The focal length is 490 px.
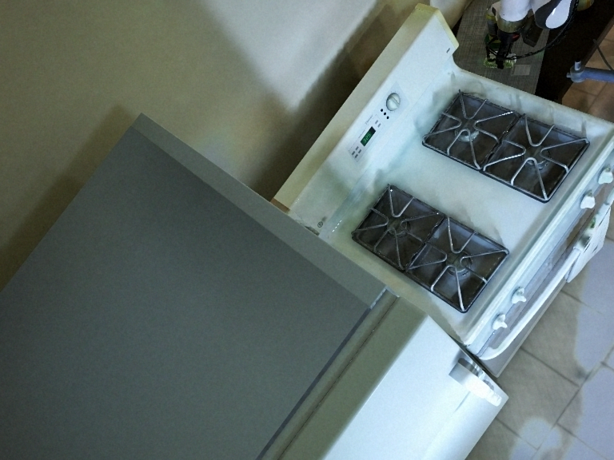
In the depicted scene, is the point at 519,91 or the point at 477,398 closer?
the point at 477,398

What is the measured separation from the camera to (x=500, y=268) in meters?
1.386

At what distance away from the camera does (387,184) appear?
5.368ft

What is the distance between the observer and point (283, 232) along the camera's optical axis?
0.777 m

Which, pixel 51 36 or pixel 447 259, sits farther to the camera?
pixel 447 259

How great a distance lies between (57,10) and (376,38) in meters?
1.046

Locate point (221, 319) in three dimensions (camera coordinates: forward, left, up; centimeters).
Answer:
(76.6, 13.3, -14.1)

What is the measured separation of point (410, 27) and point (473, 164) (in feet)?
1.517

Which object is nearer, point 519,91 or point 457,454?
point 519,91

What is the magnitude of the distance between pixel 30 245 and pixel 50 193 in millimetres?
139

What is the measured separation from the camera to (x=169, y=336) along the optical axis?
0.797 metres

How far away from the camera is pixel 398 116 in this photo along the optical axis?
151.8 cm

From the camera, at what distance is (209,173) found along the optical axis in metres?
0.890

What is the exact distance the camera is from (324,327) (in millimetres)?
690

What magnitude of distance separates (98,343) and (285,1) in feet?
3.255

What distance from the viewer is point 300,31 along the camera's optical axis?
1418 mm

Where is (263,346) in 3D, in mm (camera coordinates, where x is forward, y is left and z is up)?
(720, 64, -171)
